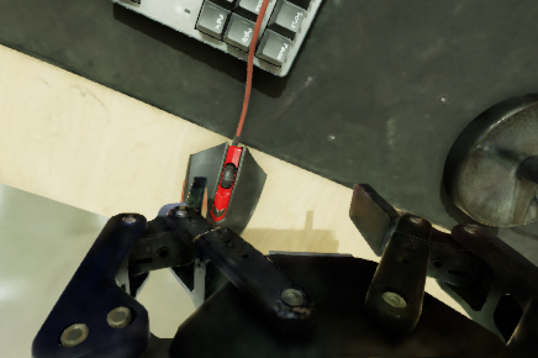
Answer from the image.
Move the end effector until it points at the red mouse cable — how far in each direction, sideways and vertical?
Left: 1.1 centimetres; up: 8.8 centimetres.

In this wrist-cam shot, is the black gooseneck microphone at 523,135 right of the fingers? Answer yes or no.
Yes.

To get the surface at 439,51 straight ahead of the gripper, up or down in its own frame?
Up.

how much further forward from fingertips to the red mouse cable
Around 3.4 centimetres.

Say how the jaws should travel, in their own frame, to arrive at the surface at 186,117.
Left: 6.3 centimetres; up: 2.4 centimetres; forward: 7.9 centimetres.

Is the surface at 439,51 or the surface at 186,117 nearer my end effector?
The surface at 186,117.

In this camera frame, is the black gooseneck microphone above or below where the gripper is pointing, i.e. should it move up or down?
Up.

